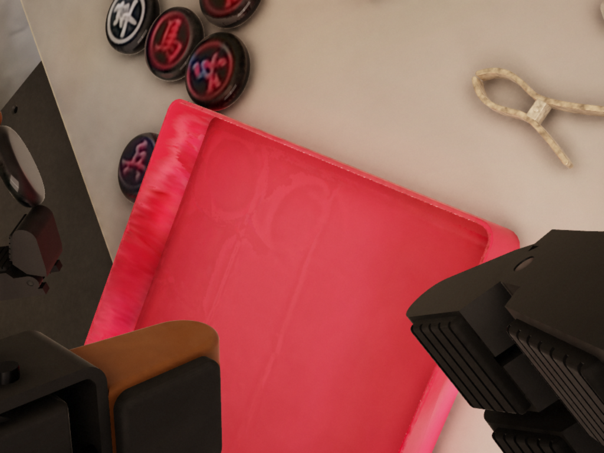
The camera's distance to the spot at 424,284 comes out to 12in.
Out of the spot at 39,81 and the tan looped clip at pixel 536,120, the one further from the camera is the spot at 39,81.
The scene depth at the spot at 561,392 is 4in.
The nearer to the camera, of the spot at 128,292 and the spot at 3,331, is the spot at 128,292.
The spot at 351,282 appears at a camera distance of 13in.
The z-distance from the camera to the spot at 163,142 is 15in.
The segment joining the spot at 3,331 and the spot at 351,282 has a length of 16in.
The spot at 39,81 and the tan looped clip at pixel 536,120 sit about 19in from each other.
